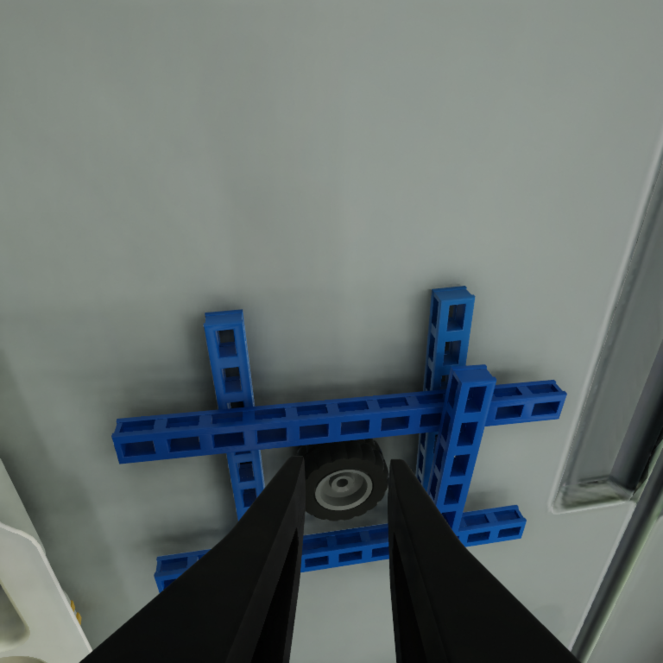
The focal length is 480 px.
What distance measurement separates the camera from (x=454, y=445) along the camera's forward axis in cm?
13.4

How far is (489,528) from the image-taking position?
170 mm

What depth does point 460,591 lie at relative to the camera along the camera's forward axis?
61 millimetres

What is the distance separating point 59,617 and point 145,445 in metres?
0.058

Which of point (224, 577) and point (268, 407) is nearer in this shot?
point (224, 577)

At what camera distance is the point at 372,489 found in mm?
153

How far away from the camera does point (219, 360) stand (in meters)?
0.126

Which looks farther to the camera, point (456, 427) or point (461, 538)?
point (461, 538)

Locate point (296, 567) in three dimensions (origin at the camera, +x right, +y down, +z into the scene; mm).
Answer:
(-7, 47, 96)

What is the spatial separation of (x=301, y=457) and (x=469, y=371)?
52 mm

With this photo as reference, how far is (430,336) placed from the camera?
141 millimetres

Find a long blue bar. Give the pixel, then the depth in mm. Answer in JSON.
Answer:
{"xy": [224, 390], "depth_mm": 132}

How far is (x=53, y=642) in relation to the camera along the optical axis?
0.470 feet

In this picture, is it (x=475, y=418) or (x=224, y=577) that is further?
(x=475, y=418)

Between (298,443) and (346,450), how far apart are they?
18 mm

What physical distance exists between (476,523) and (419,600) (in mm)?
118

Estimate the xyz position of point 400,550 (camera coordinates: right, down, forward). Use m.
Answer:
(0.012, 0.038, 0.083)

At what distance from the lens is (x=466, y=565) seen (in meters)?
0.066
